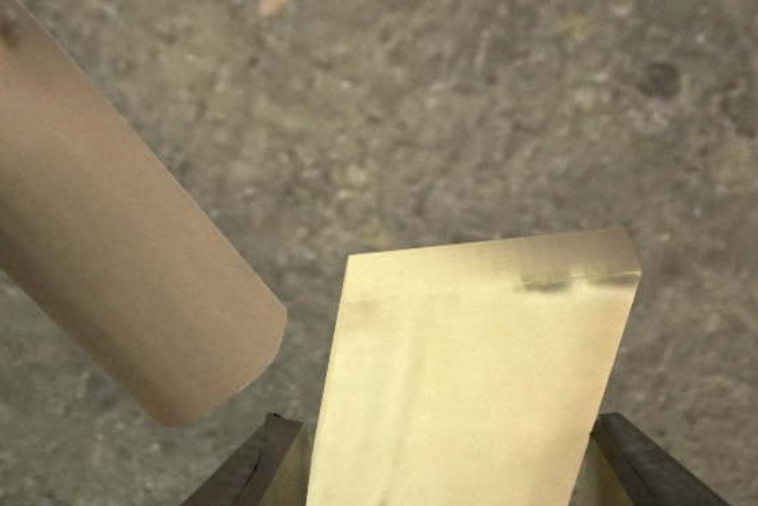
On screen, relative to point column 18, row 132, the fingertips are lower.
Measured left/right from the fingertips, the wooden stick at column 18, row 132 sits 7.4 centimetres left.
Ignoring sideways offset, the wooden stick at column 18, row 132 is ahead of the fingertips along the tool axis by 7.9 centimetres.
